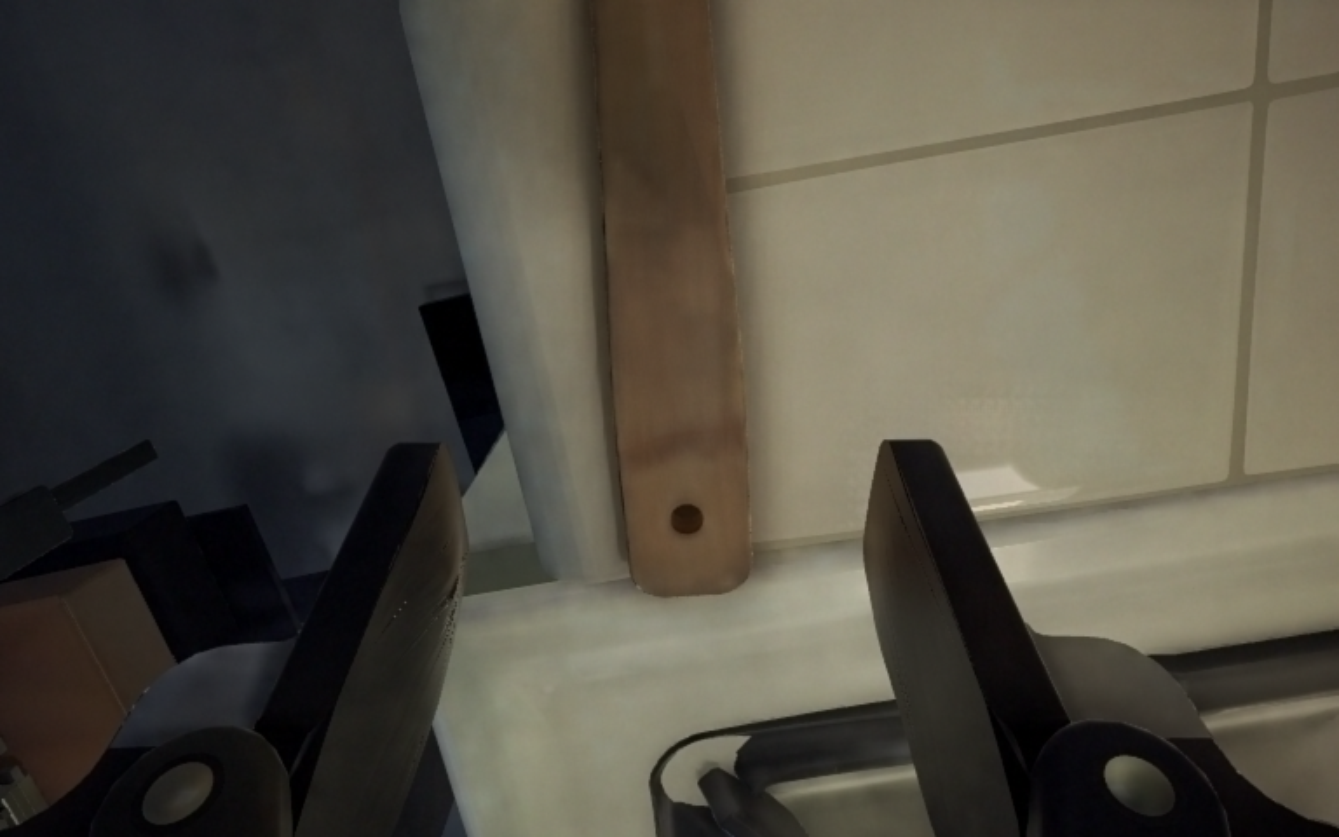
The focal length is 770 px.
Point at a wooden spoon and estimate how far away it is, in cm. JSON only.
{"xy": [689, 429], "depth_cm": 15.6}
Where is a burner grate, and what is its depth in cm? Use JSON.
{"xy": [806, 740], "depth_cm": 18.9}
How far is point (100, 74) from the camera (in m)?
0.991
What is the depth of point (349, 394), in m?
1.124
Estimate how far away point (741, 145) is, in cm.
14.6
